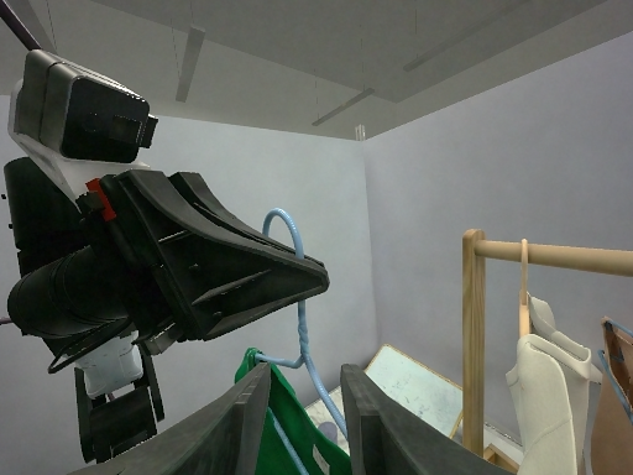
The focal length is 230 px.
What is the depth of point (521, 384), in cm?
28.0
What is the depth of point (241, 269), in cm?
14.0
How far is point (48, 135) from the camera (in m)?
0.11
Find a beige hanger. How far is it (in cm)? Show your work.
Location: (524, 308)
Edges: (525, 239), (525, 335)
Size in the image = 335 - 239 = 96 px
Actual size ≈ 14.0 cm
Distance = focal length * actual size / size in the image = 230 * 14.0 / 96 = 33.5 cm
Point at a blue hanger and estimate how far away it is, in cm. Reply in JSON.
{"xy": [303, 344], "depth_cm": 15.0}
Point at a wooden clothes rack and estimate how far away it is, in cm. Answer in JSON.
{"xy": [474, 395], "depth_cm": 45.0}
